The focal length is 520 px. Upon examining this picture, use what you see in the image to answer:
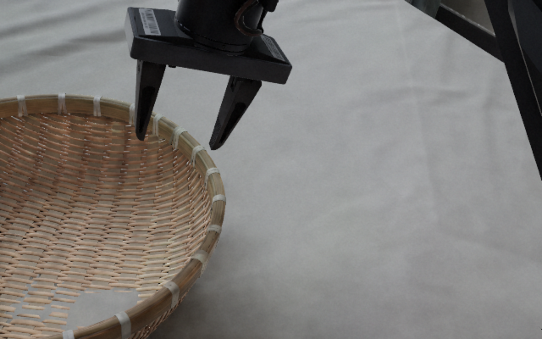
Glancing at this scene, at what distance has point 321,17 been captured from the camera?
37.79 inches

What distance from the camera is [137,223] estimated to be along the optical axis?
1.617 feet

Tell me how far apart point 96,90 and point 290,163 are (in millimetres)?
277

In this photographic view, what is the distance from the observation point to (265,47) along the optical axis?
37.7 cm

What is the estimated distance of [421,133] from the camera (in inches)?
27.45

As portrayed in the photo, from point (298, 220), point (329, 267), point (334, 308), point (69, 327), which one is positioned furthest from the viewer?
point (298, 220)

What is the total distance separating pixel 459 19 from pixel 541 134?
2061mm

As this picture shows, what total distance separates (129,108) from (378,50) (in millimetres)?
525

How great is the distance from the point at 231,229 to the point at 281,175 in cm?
10.7

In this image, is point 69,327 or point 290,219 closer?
point 69,327

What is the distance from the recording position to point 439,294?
0.481m

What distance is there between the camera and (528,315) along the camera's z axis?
1.558 ft

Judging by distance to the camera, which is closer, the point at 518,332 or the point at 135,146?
the point at 518,332

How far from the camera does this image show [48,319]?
40.9 cm

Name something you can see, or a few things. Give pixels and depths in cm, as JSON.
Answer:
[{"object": "woven basket", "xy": [171, 297], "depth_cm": 34.9}]

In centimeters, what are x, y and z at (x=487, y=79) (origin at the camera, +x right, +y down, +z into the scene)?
(35.6, -14.8, 85.8)

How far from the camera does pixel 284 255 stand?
0.496m

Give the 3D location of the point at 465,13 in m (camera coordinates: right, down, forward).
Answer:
(0.722, -0.577, 1.938)
